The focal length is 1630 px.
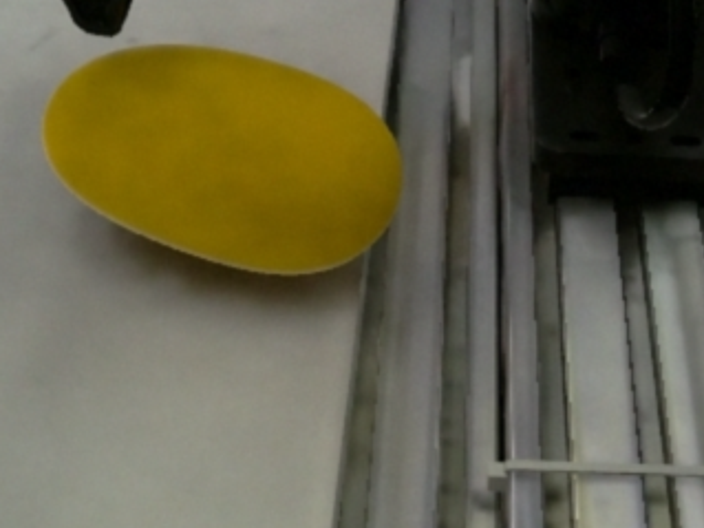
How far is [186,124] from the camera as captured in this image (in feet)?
1.693

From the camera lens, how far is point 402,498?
49.8cm

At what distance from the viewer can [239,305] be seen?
543mm

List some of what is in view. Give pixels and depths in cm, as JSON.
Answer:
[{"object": "yellow mango", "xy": [171, 118], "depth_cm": 51.8}]

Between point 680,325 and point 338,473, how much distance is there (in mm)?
130

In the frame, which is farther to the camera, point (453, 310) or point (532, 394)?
point (453, 310)

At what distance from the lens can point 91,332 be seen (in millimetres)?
535

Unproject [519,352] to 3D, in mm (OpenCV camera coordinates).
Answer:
(54, 29, 527)

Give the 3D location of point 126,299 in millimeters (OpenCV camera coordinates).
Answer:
(-75, 12, 547)

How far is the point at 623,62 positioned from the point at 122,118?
7.72 inches

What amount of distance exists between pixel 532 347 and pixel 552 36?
14.9cm

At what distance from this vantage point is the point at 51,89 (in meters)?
0.645

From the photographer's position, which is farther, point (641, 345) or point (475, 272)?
point (475, 272)

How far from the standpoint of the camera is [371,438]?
0.518 metres

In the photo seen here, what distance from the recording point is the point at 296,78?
0.525m

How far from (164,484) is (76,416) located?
0.041 metres

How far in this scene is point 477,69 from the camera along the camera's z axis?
681 mm

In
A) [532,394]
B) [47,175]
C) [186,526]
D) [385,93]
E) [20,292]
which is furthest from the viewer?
[385,93]
